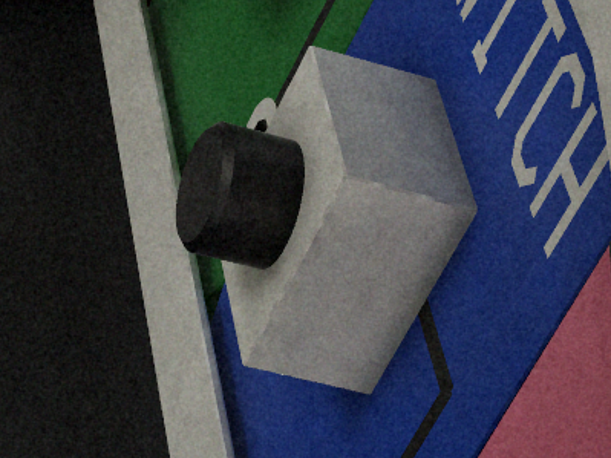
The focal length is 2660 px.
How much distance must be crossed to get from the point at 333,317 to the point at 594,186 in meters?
0.044

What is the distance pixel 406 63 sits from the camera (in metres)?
0.336

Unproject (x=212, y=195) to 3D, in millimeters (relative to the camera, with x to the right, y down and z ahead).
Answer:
(-11, -4, 310)

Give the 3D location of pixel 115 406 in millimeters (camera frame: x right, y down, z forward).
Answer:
(-31, 29, 430)

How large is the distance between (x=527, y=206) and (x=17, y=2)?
241 millimetres

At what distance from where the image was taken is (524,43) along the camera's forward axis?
0.306 m

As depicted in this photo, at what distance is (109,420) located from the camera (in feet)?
1.402

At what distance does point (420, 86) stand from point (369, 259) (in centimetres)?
2.6

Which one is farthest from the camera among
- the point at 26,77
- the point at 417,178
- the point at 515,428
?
the point at 26,77

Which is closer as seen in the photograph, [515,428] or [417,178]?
[515,428]

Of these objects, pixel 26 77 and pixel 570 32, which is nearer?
pixel 570 32

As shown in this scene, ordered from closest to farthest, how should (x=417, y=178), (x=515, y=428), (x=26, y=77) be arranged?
(x=515, y=428), (x=417, y=178), (x=26, y=77)

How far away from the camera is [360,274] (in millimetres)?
310

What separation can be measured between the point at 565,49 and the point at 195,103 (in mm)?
121

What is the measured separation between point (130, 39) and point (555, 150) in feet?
0.493

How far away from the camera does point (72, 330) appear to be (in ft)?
1.458

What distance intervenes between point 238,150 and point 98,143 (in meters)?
0.177

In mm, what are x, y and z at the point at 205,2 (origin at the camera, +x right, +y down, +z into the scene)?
(-15, -35, 414)

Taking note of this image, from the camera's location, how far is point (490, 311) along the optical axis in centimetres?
29.8

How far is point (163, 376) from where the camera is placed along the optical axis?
0.379 metres

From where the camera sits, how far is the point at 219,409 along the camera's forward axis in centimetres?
35.7

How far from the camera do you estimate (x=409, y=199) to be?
30.4 centimetres
